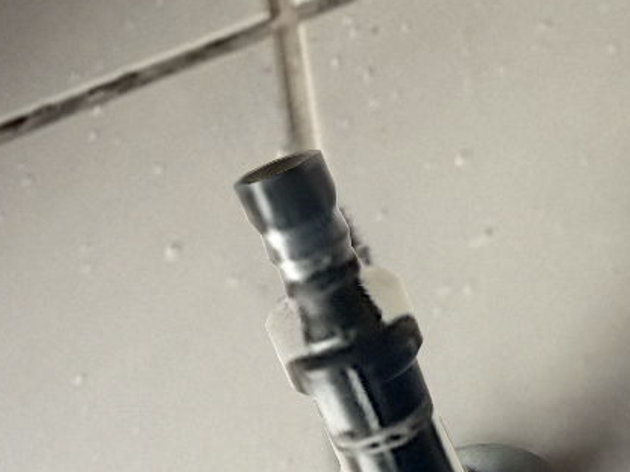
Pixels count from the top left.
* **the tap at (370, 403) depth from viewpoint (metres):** 0.21
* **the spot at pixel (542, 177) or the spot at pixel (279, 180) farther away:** spot at pixel (542, 177)
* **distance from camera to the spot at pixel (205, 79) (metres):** 0.37
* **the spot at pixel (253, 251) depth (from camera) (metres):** 0.33
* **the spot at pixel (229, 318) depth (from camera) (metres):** 0.33
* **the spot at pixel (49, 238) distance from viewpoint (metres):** 0.36
